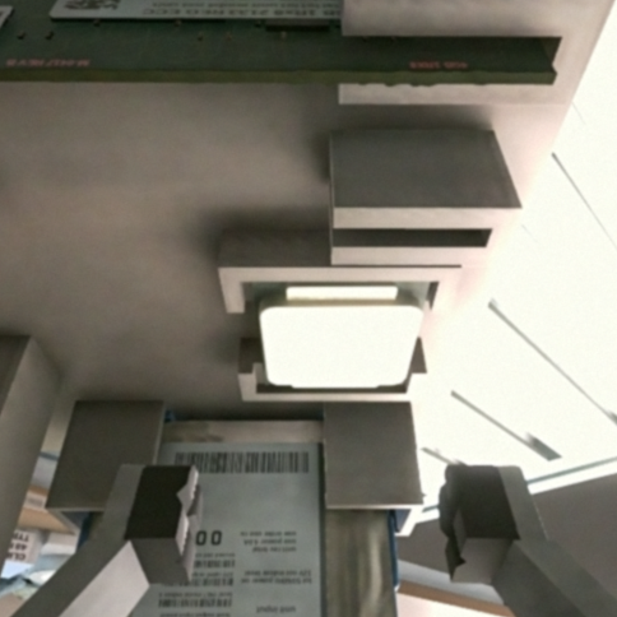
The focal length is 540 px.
Between the point at column 314, row 247 and the point at column 408, row 497, the one that comes first in depth is the point at column 314, row 247.
The silver cpu located at column 318, row 343 sits 148 millimeters from the camera.
The point at column 205, row 514 lies at a distance from the silver cpu located at column 318, row 343 of about 82 millimeters.
